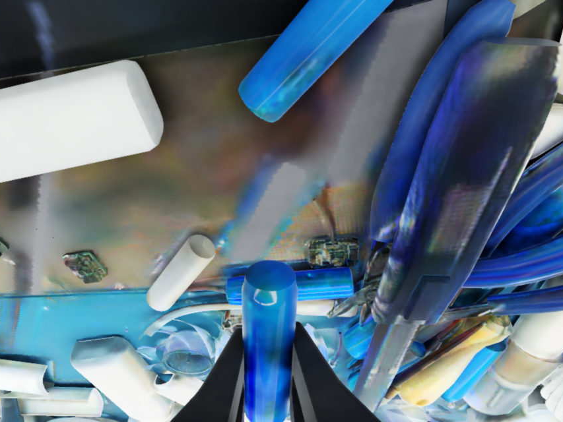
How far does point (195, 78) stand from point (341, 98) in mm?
43

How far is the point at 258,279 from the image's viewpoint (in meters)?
0.088

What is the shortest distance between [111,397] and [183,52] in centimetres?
19.3

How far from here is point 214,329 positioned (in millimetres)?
186

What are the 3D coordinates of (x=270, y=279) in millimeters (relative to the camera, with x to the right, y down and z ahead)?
(-3, 16, 88)

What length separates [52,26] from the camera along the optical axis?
9.7 cm

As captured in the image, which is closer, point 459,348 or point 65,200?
point 65,200

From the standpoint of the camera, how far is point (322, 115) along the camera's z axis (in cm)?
11.5

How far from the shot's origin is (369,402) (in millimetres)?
192

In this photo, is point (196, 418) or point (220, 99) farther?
point (220, 99)

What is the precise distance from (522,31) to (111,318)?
19.3 cm

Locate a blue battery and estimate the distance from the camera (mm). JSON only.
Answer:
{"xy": [269, 369], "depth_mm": 96}

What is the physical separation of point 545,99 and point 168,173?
108 mm

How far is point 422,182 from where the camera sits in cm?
10.8

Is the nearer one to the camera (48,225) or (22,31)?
(22,31)

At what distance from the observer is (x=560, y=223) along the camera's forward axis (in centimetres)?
12.8

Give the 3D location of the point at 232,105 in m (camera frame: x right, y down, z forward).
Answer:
(-0.015, -0.032, 0.112)

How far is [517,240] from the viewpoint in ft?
0.454
